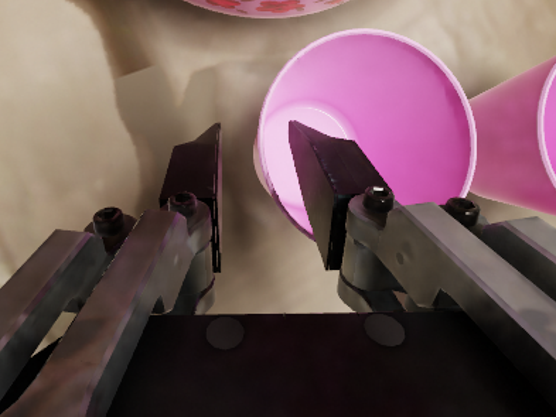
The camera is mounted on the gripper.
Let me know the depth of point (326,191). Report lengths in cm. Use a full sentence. The camera sees point (326,191) at a depth of 8.6 centimetres.
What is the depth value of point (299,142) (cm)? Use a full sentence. The camera sees point (299,142) at a depth of 11.4 centimetres.
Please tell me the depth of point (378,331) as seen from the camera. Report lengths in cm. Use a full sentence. Looking through the camera, point (378,331) is about 5.0 centimetres away.
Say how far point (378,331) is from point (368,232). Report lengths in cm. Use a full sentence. A string stretched from point (378,331) to point (368,232) would measure 2.4 centimetres.
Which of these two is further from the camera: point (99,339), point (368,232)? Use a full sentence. Out of point (99,339) and point (368,232), the one further from the camera is point (368,232).
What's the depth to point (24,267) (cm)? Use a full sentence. In this image, the depth of point (24,267) is roughly 4.6 centimetres.
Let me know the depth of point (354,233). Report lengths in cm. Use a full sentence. Point (354,233) appears at a camera distance of 7.4 centimetres.
